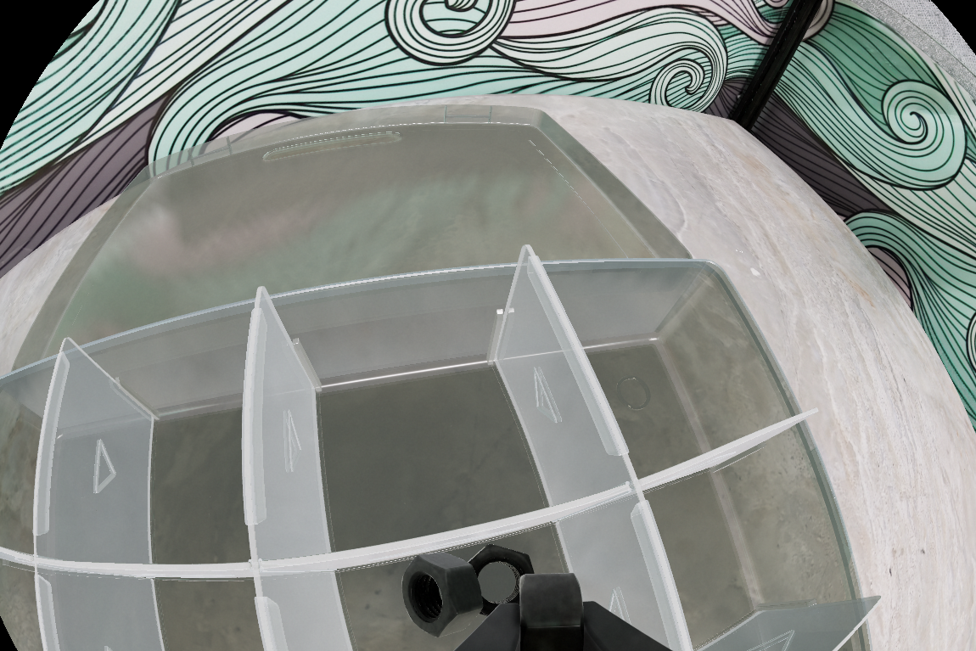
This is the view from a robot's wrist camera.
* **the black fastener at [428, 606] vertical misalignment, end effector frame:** down by 0.4 inches
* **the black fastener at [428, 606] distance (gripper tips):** 1.5 inches
